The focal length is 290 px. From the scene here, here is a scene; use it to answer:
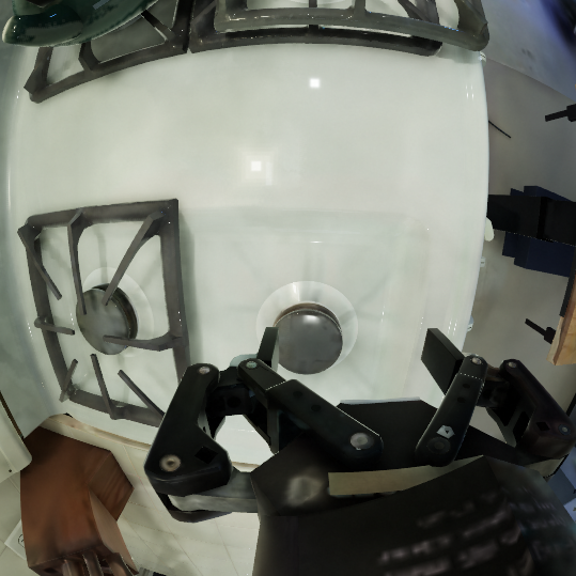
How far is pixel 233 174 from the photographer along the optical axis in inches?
8.67

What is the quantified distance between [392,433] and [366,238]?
20.2cm

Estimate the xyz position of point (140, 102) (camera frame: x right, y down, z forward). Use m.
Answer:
(-0.138, -0.173, 0.203)

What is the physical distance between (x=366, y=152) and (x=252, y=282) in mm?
158

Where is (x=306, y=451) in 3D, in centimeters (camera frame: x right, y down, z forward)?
(0.5, 4.7, 7.3)

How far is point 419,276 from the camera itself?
240 millimetres

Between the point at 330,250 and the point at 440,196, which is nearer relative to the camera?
the point at 440,196

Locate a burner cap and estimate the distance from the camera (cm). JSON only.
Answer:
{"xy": [302, 348], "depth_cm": 25.7}

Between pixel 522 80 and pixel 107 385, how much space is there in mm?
1919

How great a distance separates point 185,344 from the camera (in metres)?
0.261

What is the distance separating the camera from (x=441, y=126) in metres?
0.194

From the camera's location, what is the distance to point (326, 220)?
23.7cm

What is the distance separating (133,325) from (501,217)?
90.5 centimetres

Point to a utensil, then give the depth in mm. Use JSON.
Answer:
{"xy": [119, 558], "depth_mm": 179}

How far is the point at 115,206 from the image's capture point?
22.4cm

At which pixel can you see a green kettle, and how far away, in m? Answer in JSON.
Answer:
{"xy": [114, 9], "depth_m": 0.111}

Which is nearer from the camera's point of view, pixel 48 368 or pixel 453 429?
pixel 453 429

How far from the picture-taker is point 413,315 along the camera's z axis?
25.2 centimetres

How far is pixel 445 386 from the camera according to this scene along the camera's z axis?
0.403 feet

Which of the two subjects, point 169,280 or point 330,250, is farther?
point 330,250
